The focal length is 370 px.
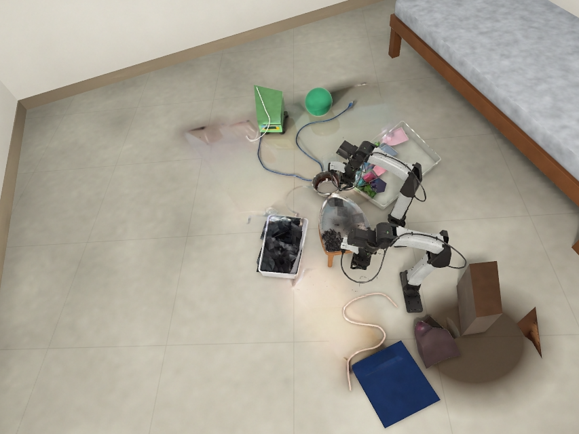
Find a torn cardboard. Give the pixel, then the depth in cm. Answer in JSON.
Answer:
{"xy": [528, 326], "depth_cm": 158.9}

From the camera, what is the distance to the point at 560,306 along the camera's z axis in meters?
1.622

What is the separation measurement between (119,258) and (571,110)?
2372 mm

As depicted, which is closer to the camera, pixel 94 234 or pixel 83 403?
pixel 83 403

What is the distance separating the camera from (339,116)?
249.0 cm

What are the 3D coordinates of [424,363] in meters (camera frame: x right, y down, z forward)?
(0.552, 0.598, 1.525)

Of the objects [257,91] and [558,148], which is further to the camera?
[257,91]

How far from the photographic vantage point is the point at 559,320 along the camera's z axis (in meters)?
1.590

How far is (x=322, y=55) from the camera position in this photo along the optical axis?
291.7 centimetres

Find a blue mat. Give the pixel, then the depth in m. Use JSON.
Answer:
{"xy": [397, 387], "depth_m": 1.511}

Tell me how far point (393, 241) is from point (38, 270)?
6.354 feet

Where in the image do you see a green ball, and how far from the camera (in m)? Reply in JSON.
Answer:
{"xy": [321, 99], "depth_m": 2.369}

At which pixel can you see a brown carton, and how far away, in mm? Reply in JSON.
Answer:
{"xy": [476, 304], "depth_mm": 1451}

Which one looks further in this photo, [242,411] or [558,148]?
[558,148]

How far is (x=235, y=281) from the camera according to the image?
187.8 cm

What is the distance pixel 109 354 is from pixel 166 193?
0.961 meters

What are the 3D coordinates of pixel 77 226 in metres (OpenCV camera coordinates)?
(-1.273, 0.059, 2.213)

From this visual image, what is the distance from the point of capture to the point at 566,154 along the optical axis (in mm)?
1621

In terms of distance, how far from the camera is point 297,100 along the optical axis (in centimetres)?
263.6

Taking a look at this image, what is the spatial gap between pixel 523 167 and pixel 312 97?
1.286 metres

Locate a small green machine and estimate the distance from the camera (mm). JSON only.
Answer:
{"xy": [277, 106], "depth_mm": 2450}

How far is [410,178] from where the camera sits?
151.8cm
